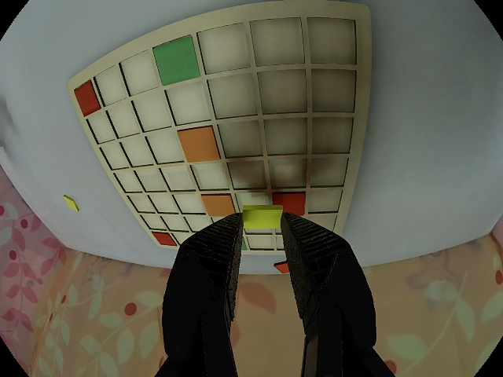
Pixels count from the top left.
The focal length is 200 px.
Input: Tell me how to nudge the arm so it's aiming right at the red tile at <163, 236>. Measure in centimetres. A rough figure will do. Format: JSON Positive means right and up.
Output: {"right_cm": -11, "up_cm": -7}
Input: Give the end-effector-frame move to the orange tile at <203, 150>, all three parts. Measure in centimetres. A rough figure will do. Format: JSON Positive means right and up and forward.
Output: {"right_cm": -4, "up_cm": 4, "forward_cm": 2}
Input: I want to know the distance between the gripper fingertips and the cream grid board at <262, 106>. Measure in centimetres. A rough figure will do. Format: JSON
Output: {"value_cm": 7}
